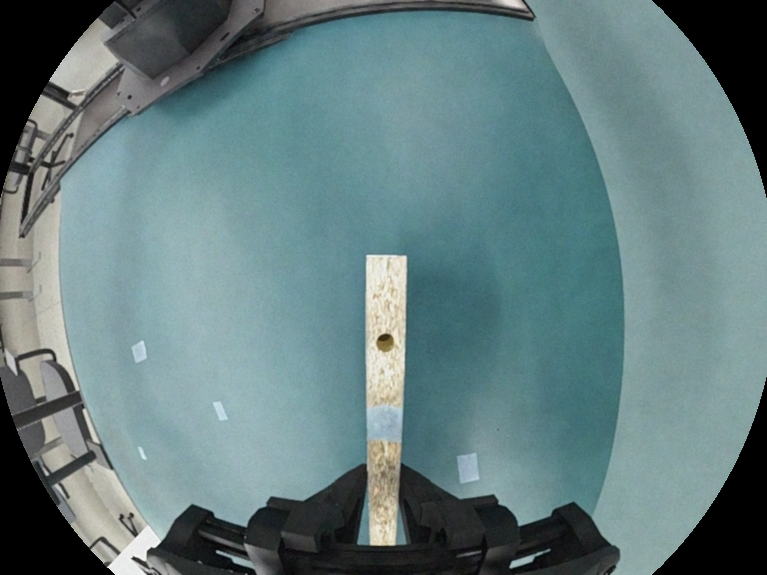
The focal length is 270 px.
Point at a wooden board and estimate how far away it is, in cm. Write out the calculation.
Pixel: (389, 394)
Edge pixels: (366, 400), (403, 400)
Span in the image = 403 − 366 = 37 px
Actual span ≈ 1.6 cm
Depth = focal length × actual span / span in the image = 270 × 1.6 / 37 = 11.7 cm
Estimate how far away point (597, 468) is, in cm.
19.0
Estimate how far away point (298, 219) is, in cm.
18.7
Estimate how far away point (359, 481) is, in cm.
11.6
